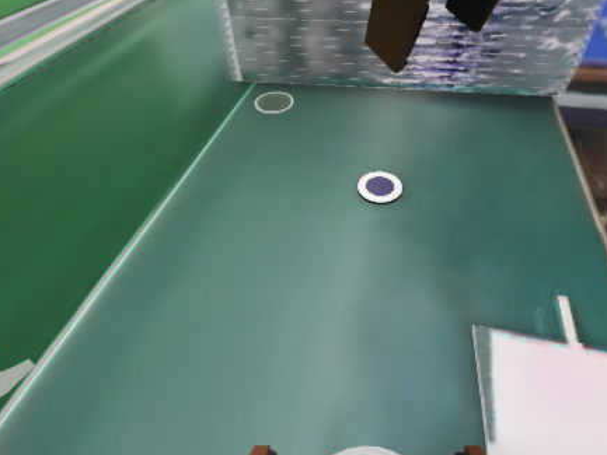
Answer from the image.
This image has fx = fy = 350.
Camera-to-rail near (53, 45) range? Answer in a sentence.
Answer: From where the picture was taken, the rail near (53, 45) is about 0.555 meters away.
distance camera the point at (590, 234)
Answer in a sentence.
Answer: Seen from the camera, the point at (590, 234) lies at a depth of 0.264 meters.
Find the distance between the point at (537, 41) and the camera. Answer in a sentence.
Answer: By my estimate, the point at (537, 41) is 0.361 meters from the camera.
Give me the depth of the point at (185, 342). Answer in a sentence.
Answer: Relative to the camera, the point at (185, 342) sits at a depth of 0.246 meters.
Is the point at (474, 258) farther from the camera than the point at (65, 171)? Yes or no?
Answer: No.
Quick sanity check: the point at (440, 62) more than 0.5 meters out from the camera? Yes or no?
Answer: No.
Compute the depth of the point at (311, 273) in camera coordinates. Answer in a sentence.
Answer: Measured from the camera, the point at (311, 273) is 0.270 meters away.
